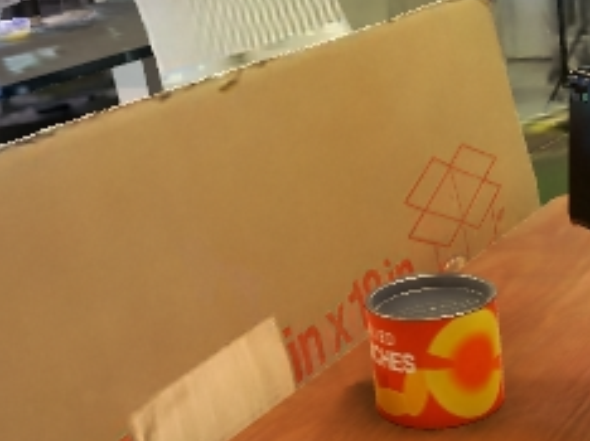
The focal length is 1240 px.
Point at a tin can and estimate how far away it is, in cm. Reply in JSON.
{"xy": [419, 384], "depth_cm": 58.7}
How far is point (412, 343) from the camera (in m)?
0.58
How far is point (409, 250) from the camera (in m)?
0.84
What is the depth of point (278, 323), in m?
0.69
